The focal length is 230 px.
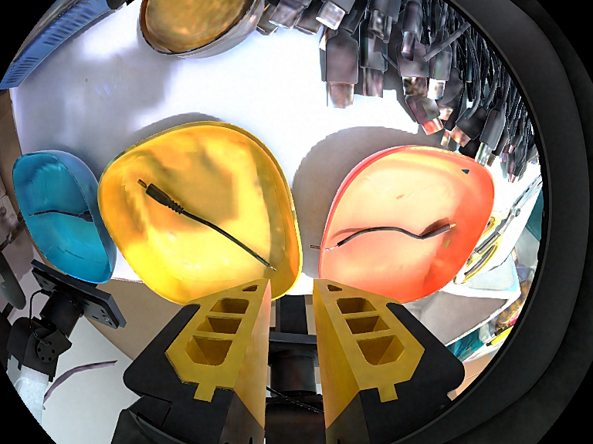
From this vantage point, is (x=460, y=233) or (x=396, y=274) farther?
(x=396, y=274)

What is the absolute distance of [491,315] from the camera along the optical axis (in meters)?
0.323

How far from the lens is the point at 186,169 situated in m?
0.138

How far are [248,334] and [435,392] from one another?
4.6cm

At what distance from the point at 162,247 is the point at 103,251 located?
8.4cm

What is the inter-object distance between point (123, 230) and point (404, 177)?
0.217 metres

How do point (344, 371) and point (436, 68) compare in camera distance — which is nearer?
point (344, 371)

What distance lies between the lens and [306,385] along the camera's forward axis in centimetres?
23.0

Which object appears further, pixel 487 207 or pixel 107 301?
pixel 107 301

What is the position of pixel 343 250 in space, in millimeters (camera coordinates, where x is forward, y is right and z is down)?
(182, 38, 24)

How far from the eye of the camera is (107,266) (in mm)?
169

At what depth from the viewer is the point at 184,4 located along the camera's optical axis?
6.9cm

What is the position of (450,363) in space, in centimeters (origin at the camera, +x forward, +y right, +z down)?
(3.5, 3.4, 3.1)

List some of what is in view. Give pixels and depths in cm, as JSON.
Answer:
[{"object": "barrel plug cable", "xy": [158, 194], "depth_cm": 13.7}, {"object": "yellow handled scissors", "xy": [497, 237], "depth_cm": 18.3}]

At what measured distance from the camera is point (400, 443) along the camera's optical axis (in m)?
0.009

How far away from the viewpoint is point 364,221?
0.548 ft

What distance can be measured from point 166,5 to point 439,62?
0.151 m

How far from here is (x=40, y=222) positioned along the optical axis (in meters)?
0.135
